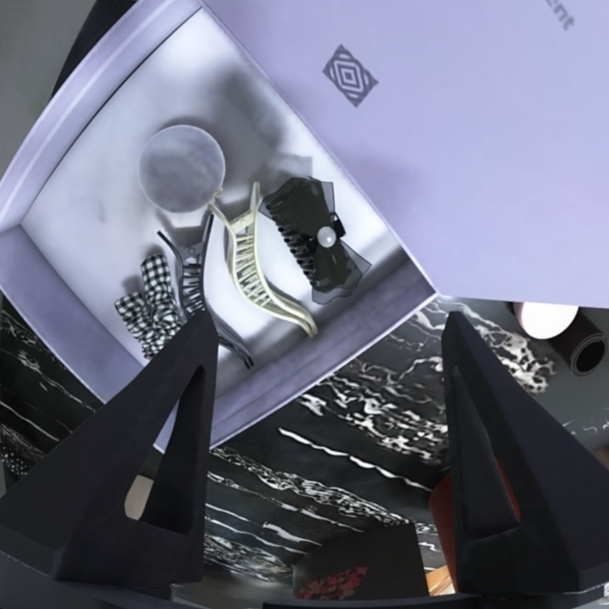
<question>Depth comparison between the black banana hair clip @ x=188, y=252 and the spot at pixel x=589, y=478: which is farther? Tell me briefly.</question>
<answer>Farther: the black banana hair clip @ x=188, y=252</answer>
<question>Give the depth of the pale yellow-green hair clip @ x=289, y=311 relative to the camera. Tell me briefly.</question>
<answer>It's about 247 mm away.</answer>
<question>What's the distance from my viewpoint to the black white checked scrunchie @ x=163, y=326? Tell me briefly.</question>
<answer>The camera is 248 mm from the black white checked scrunchie @ x=163, y=326.</answer>
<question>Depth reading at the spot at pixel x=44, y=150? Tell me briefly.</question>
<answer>It's 195 mm away.</answer>
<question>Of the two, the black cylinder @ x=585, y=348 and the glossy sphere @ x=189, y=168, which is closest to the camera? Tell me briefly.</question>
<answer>the glossy sphere</answer>
